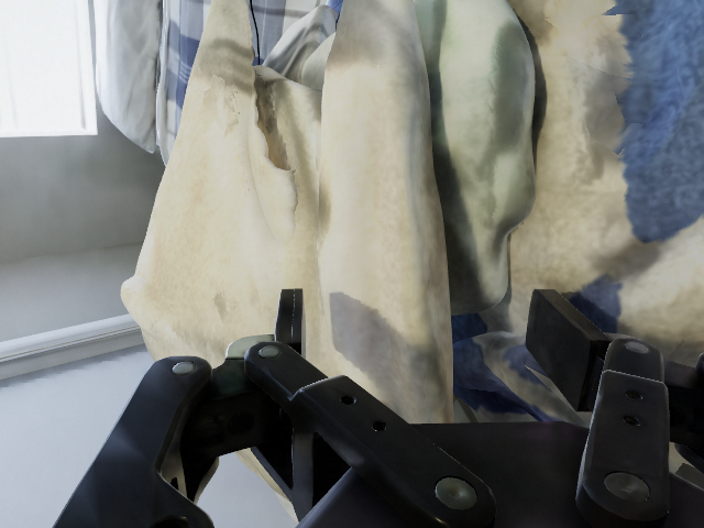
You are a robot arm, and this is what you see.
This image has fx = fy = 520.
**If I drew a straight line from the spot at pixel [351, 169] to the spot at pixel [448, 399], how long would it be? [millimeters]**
roughly 82 millimeters

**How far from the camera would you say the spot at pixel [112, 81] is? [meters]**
Roughly 1.380 meters.

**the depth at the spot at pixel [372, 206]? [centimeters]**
The depth is 16.5 centimeters.

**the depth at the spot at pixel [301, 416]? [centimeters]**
The spot at pixel [301, 416] sits about 10.0 centimeters away.

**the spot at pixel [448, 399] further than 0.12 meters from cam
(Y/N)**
Y

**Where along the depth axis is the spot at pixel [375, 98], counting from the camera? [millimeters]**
I'd estimate 158 millimeters.

